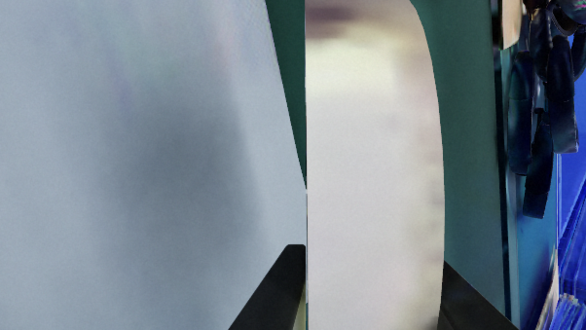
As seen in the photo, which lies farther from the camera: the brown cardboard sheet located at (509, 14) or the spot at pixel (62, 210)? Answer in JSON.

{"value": "brown cardboard sheet located at (509, 14)"}

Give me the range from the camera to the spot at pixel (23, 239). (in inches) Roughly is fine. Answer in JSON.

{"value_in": 6}

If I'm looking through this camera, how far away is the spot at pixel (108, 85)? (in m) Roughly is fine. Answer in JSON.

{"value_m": 0.18}

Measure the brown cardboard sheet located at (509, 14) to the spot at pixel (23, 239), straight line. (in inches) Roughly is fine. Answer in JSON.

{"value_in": 23}

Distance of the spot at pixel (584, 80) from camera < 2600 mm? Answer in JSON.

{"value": true}

